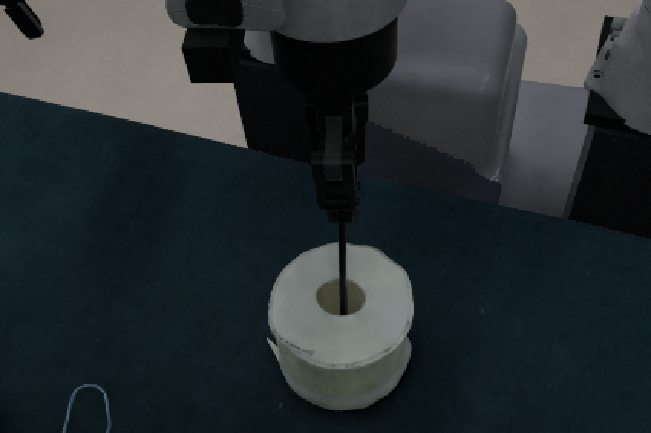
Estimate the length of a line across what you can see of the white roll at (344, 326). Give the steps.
Real span ≈ 12.3 cm
Endpoints: (268, 323), (408, 329)
Span in pixels = √((408 − 268)² + (329 − 323)²) = 140 px
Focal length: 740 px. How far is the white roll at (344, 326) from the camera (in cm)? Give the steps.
Distance from the camera = focal length × real span / span in pixels = 740 × 12.3 / 140 = 65.0 cm
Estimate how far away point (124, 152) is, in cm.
94.0
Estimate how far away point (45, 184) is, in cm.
91.3
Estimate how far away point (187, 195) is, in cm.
88.8
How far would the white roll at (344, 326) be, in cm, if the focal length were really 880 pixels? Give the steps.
Distance from the camera = focal length × real span / span in pixels = 880 × 12.3 / 140 = 77.3 cm
